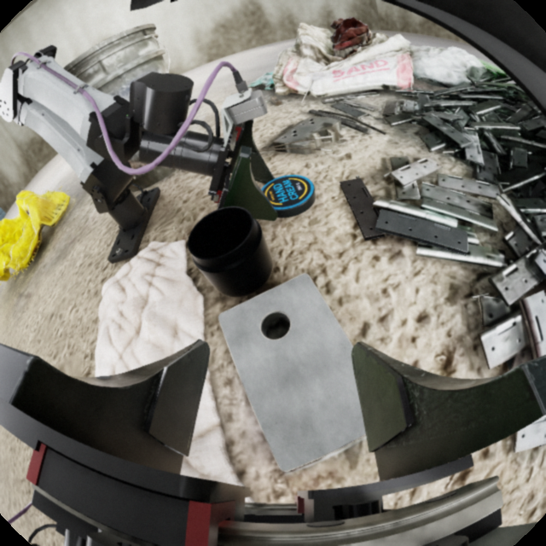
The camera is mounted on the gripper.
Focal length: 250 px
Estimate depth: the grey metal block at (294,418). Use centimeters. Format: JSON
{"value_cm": 18.9}

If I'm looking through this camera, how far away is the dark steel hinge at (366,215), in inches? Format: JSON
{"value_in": 12.3}

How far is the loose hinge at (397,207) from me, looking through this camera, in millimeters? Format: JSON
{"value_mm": 301}

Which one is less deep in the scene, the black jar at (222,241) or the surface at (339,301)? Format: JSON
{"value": "surface at (339,301)"}

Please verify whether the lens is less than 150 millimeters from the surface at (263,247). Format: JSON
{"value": false}

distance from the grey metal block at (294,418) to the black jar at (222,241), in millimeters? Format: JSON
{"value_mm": 226}

